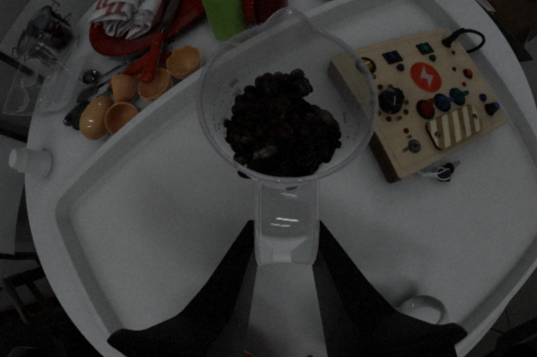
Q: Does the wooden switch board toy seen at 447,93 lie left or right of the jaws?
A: right
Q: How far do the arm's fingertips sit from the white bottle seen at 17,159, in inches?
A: around 15.5 in
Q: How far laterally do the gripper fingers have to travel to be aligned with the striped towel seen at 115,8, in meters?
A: left: 0.219 m
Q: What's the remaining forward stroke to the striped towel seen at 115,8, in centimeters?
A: around 26.3 cm
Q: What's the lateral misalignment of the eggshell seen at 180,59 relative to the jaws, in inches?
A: left: 4.8 in
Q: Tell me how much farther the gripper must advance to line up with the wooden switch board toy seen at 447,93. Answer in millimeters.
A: around 171 mm
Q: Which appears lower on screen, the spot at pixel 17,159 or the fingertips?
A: the fingertips
